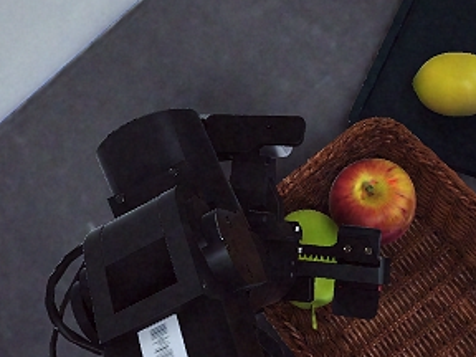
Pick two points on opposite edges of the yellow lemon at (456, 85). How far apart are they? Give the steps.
Physical span ≈ 5.4 cm
Opposite edges: (456, 53), (456, 115)
Apparent span = 115 − 53 = 62 px
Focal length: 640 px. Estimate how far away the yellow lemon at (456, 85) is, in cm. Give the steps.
Depth = focal length × physical span ÷ apparent span = 640 × 5.4 ÷ 62 = 55.7 cm
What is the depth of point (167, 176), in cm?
31.3
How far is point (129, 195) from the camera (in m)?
0.32
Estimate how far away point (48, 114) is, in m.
0.74
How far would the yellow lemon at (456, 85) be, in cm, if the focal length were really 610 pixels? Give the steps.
Depth = focal length × physical span ÷ apparent span = 610 × 5.4 ÷ 62 = 53.1 cm
